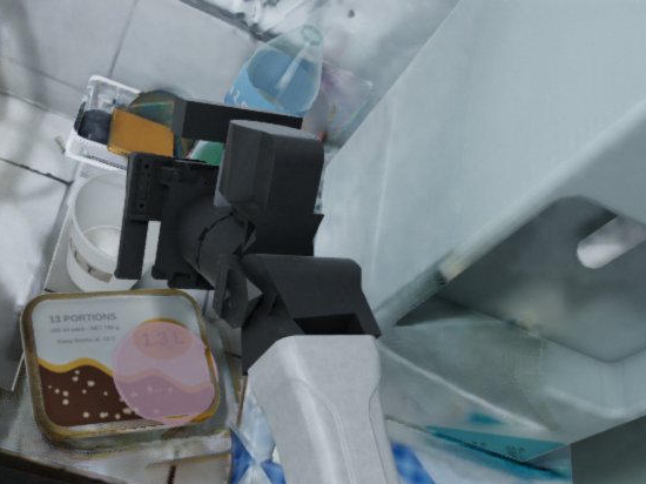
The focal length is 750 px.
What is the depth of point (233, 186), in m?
0.480
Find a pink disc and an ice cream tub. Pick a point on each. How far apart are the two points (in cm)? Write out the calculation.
Pink disc: at (148, 370), depth ~ 79.8 cm
Ice cream tub: at (76, 347), depth ~ 78.0 cm
Difference across the image ~ 7.7 cm
Depth difference = 79.8 - 78.0 = 1.8 cm
Total distance = sqrt(difference across the image**2 + depth difference**2) = sqrt(7.7**2 + 1.8**2) = 7.9 cm
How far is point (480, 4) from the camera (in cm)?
69.3
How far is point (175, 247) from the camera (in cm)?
58.2
